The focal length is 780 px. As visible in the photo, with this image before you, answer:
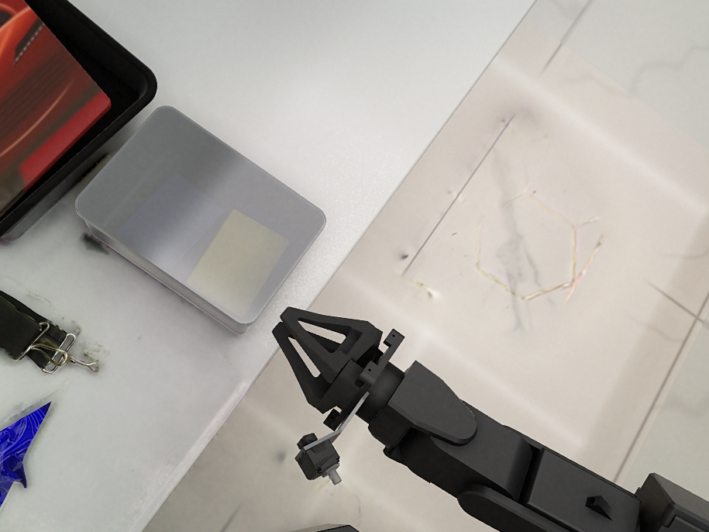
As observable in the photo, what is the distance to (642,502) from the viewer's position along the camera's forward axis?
0.70 meters

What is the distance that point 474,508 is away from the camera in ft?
2.24

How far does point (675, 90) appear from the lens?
1.92 metres

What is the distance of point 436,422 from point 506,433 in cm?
7.5

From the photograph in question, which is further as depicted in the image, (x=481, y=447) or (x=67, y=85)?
(x=67, y=85)

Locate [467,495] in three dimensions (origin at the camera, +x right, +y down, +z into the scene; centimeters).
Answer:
(9.8, 19.9, 67.4)

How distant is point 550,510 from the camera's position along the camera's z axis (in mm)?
662

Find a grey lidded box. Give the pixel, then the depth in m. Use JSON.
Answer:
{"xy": [209, 232], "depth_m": 0.751}

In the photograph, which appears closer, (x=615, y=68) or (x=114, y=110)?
(x=114, y=110)

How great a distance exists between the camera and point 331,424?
28.57 inches

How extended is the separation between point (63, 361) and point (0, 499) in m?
0.13

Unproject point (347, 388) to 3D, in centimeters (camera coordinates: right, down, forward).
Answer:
(-0.6, 10.5, 67.0)

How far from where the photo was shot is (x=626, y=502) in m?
0.69

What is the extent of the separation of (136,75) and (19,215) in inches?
7.45

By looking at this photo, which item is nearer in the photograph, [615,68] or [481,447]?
[481,447]

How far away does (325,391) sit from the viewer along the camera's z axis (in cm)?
70.9

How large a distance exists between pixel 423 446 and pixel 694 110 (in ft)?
5.08

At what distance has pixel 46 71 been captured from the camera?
2.529 ft
